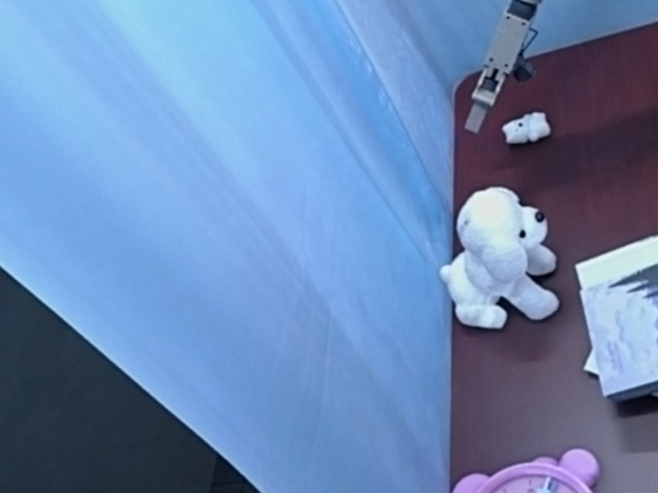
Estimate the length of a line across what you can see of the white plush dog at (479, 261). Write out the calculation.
Physical size ≈ 14.9 cm
Opposite edges: (440, 270), (543, 247)
Size in the image = √((543 − 440)² + (270 − 247)²) = 106 px
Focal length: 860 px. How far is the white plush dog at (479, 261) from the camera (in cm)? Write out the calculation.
Depth = focal length × physical size / size in the image = 860 × 14.9 / 106 = 120.9 cm
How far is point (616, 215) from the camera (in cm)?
125.5
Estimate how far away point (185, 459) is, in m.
2.11
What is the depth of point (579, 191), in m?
1.32
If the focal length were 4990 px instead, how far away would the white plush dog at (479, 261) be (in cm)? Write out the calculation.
Depth = focal length × physical size / size in the image = 4990 × 14.9 / 106 = 701.4 cm
